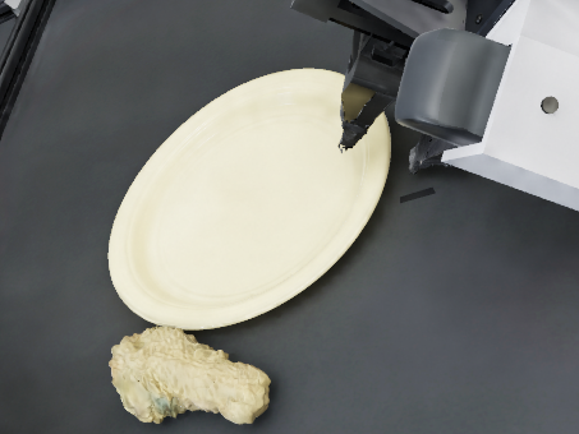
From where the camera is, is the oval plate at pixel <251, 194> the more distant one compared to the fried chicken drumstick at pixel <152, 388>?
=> yes
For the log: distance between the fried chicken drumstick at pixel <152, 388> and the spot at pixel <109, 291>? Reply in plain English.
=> The segment joining the fried chicken drumstick at pixel <152, 388> and the spot at pixel <109, 291> has a length of 0.114 metres.
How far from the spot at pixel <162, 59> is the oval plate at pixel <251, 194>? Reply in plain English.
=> The distance from the oval plate at pixel <251, 194> to the spot at pixel <162, 59> is 0.191 metres.
